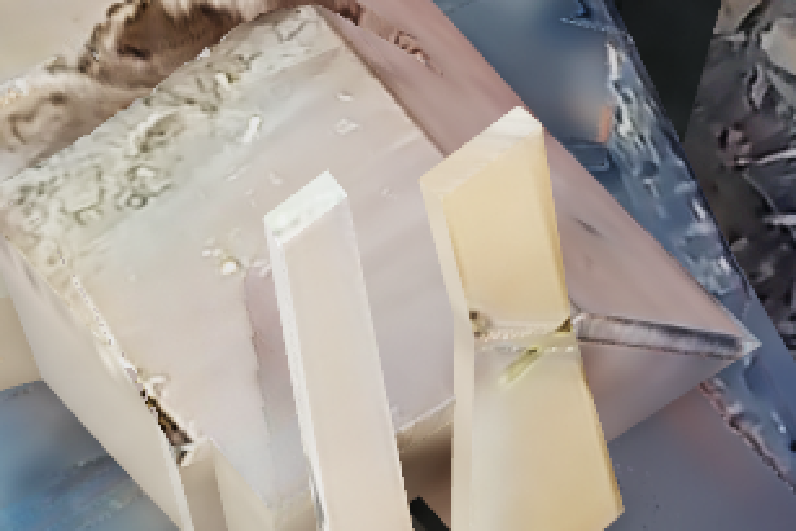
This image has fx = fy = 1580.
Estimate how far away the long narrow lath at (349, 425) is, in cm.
58.8
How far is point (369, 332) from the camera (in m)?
0.570
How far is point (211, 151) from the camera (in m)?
0.732
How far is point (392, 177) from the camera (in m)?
0.733
